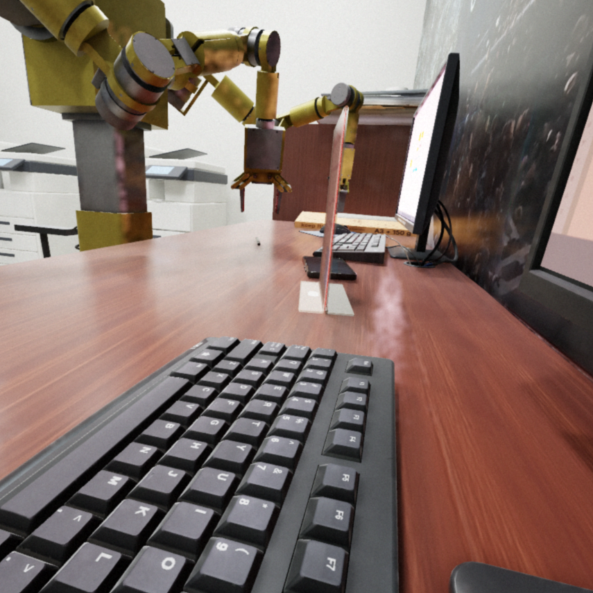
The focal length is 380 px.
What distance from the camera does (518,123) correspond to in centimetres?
67.7

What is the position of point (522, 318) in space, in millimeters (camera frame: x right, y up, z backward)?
(308, -33, -543)

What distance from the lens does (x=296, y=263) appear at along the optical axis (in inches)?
29.37

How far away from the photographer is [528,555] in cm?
14.8

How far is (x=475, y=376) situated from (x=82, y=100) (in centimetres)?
87.7

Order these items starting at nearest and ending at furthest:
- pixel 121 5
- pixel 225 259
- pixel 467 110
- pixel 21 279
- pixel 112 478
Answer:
pixel 112 478, pixel 21 279, pixel 225 259, pixel 121 5, pixel 467 110

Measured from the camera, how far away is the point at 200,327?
0.357m

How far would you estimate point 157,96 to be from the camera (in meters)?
0.614

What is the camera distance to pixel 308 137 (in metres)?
1.809

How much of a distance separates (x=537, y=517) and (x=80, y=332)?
0.342m

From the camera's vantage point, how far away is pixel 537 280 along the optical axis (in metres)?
0.231

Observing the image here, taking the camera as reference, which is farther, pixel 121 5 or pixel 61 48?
pixel 121 5

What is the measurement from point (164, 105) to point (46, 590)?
1129 mm

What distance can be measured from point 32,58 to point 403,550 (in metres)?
1.036

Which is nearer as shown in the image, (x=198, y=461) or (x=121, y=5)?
(x=198, y=461)

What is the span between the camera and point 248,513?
0.124 meters

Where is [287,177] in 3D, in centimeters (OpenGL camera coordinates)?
(-5.9, 57.7, -187.4)
